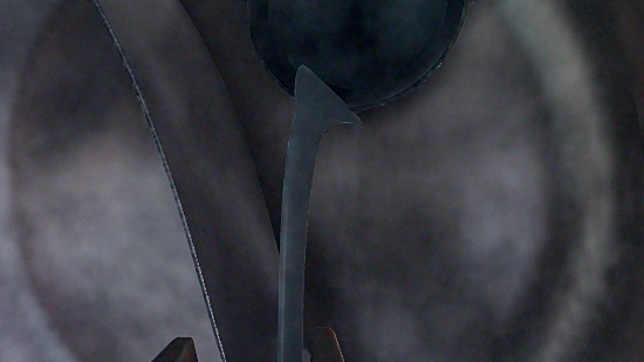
Question: Along the approach direction, how far must the gripper still advance to reach the black disc near (336,66), in centimeters?
Answer: 11.0

Question: Along the approach direction, how far must the gripper still advance to reach the surface at (170,278), in centimeters?
Answer: 9.2

Question: The black disc near (336,66), left or right of the fingertips, and how much, in centimeters?
Answer: 1.4 right

